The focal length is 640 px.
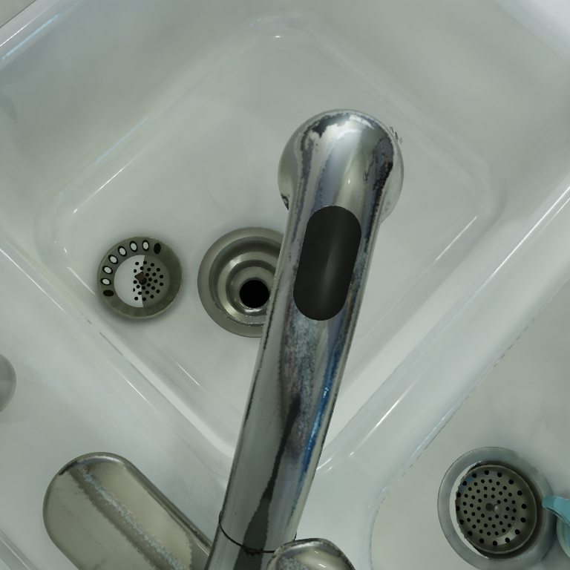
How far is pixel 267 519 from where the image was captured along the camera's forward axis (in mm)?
236

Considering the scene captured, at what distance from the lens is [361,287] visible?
0.230m

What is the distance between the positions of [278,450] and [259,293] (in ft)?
1.586

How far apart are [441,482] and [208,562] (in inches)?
15.74

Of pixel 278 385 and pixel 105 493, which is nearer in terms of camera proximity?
pixel 278 385

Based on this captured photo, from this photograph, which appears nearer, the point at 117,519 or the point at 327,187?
the point at 327,187

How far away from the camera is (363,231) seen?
230 millimetres

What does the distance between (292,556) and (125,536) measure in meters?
0.250

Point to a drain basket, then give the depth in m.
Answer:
(159, 285), 0.640 m

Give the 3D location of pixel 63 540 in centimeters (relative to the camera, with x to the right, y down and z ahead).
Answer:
(-13.0, 15.0, 37.5)

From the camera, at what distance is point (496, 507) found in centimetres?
60.9

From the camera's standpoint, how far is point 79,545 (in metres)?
0.374

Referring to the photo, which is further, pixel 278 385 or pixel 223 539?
pixel 223 539

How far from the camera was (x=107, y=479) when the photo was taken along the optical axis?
383 mm

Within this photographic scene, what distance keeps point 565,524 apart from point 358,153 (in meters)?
0.485

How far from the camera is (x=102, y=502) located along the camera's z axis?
1.244ft

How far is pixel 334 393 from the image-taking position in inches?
9.03

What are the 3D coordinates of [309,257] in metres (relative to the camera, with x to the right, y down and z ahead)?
(0.009, -0.010, 0.224)
